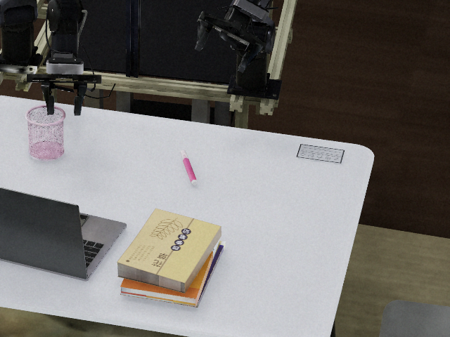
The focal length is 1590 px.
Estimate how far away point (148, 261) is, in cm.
306.9
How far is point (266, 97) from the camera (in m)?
3.777
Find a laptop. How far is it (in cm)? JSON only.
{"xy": [63, 232], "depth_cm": 303.7}
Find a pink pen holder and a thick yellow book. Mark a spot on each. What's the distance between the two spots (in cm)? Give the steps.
Pink pen holder: pixel (35, 149), depth ≈ 351.8 cm
Thick yellow book: pixel (167, 234), depth ≈ 315.0 cm
Offset across the image ≈ 35.1 cm
Depth offset = 351.8 - 315.0 = 36.8 cm
Total distance = √(offset across the image² + depth offset²) = √(35.1² + 36.8²) = 50.9 cm
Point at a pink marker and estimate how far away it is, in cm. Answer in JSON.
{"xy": [190, 173], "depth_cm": 343.8}
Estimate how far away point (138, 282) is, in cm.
306.3
